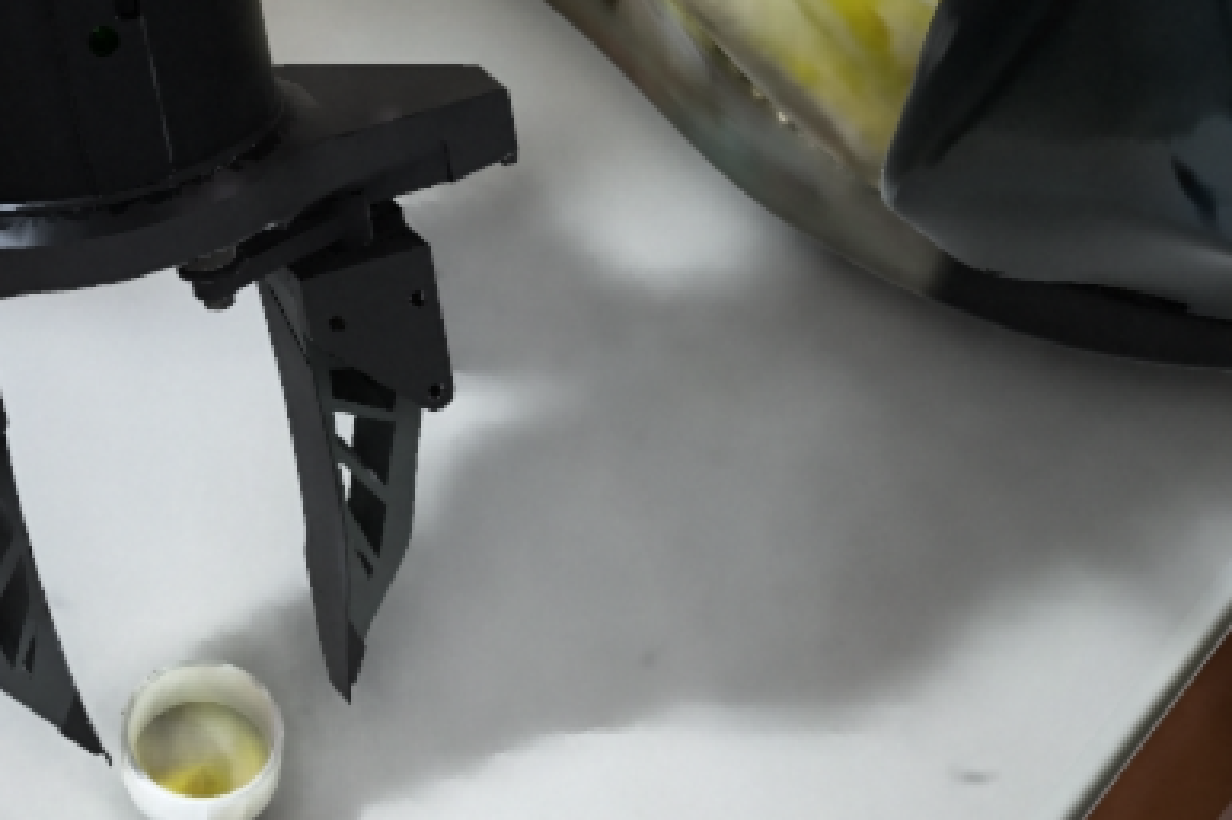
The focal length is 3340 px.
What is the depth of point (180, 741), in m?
0.660
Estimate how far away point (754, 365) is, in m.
0.716
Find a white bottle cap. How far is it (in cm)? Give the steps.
Location: (228, 754)
Endpoints: (121, 748), (284, 748)
Span in pixels = 284 − 121 = 163 px
Physical span ≈ 3.1 cm
Distance = focal length × physical span ÷ span in pixels = 3340 × 3.1 ÷ 163 = 63.5 cm
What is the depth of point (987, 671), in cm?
69.3
